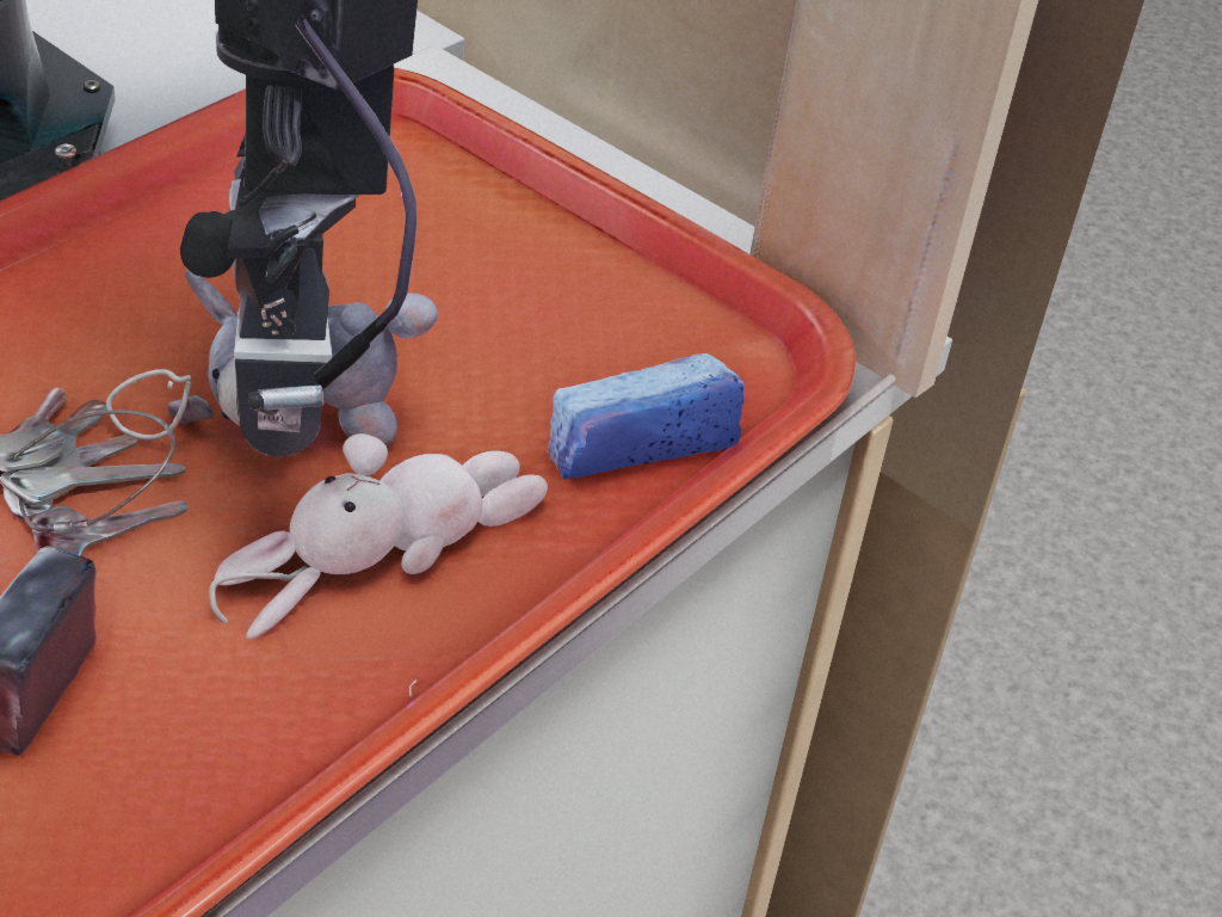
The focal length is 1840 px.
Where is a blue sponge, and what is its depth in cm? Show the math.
Pixel: (600, 413)
Endpoints: (550, 432), (743, 395)
Size in the image = √((743 - 550)² + (432 - 395)²) = 197 px
Physical size ≈ 7.1 cm
Depth = focal length × physical size / size in the image = 1840 × 7.1 / 197 = 66.3 cm
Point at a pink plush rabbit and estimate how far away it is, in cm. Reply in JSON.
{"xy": [358, 539], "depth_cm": 59.0}
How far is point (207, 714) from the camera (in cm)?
56.2
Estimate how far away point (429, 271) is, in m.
0.734
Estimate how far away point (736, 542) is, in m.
0.699
